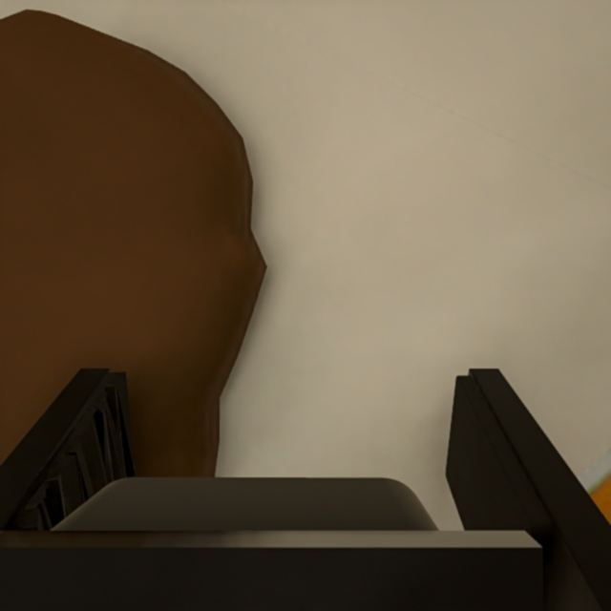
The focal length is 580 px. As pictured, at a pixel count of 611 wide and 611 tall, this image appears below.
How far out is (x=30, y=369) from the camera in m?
0.141

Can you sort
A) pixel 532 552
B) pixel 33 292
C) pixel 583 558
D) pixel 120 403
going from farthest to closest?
pixel 33 292 → pixel 120 403 → pixel 583 558 → pixel 532 552

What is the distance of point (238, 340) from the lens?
162mm

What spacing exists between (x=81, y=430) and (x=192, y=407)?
1.87 inches

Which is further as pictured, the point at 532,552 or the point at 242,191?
the point at 242,191

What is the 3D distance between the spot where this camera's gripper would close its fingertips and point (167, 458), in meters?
0.037

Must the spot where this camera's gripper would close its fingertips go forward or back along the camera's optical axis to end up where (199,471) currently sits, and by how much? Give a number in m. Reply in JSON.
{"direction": "forward", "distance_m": 0.025}

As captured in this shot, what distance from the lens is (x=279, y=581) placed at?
0.079 feet

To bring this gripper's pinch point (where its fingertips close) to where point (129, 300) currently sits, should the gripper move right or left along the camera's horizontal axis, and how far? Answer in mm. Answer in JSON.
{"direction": "left", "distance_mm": 40}

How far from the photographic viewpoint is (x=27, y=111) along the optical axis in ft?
0.461

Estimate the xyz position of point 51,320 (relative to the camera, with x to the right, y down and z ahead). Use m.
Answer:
(-0.063, 0.004, 0.143)

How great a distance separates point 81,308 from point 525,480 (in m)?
0.108

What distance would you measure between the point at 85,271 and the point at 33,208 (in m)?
0.021

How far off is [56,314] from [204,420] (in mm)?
48

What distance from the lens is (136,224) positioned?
0.142m

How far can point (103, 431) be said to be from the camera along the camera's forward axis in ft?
0.364

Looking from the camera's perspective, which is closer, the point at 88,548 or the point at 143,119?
the point at 88,548

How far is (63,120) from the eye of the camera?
0.140 m

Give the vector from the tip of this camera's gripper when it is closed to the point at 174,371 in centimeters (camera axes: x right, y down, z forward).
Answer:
(-2.9, -1.1, 1.4)

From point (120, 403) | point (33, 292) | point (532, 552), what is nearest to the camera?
point (532, 552)

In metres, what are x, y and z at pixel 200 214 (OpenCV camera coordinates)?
(-0.027, -0.023, 0.146)

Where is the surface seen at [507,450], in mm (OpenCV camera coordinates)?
(35, 25, 99)

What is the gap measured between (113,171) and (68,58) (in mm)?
30

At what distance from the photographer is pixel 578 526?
0.081 meters

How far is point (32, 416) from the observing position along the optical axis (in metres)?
0.139

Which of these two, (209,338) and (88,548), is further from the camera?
(209,338)
